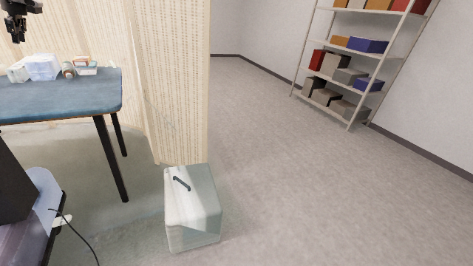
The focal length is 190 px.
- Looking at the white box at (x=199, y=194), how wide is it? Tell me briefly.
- About 293 millimetres.
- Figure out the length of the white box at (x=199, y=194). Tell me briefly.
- That's around 488 millimetres.
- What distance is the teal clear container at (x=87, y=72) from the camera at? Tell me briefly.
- It's about 1187 millimetres away.
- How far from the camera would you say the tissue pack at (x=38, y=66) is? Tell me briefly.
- Looks like 1024 millimetres.
